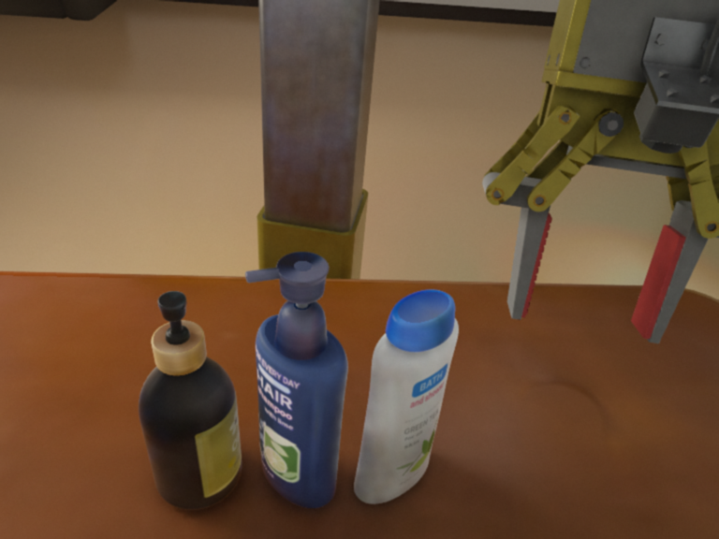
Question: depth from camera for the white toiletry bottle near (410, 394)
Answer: 16.5 inches

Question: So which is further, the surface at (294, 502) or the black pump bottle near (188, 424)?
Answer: the surface at (294, 502)

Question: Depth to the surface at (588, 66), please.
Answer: 9.4 inches

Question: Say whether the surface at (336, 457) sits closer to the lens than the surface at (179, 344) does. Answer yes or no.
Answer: no

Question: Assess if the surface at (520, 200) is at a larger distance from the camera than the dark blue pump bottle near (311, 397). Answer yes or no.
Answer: no

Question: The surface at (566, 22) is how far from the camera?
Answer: 9.5 inches

